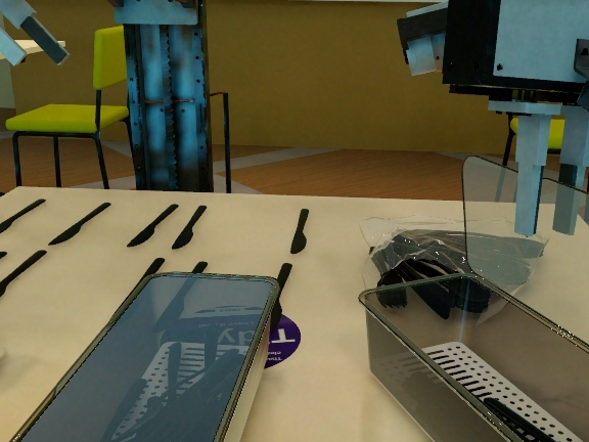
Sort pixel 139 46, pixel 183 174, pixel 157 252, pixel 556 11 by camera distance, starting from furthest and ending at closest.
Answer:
pixel 183 174 > pixel 139 46 > pixel 157 252 > pixel 556 11

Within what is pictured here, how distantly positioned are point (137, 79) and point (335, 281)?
693 mm

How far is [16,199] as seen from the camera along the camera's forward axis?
96.5 cm

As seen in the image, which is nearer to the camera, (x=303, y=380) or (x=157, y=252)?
(x=303, y=380)

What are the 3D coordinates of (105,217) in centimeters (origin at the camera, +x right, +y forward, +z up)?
(-24.5, 89.1, 0.5)

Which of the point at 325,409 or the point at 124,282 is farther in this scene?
the point at 124,282

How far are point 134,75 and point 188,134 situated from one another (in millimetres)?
144

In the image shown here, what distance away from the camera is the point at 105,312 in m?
0.638

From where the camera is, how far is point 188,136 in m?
1.278

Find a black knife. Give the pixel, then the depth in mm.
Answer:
(187,230), 836 mm

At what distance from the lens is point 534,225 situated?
430mm

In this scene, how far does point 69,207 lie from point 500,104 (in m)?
0.674

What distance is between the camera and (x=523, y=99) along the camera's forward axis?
0.410 meters

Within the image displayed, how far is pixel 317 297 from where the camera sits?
66.7 centimetres

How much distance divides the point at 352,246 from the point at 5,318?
1.230 feet

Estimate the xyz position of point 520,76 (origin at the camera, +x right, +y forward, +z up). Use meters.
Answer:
(0.130, 0.385, 0.083)

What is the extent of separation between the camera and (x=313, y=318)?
62.4 centimetres

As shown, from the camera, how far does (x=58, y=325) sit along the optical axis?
61.4 cm
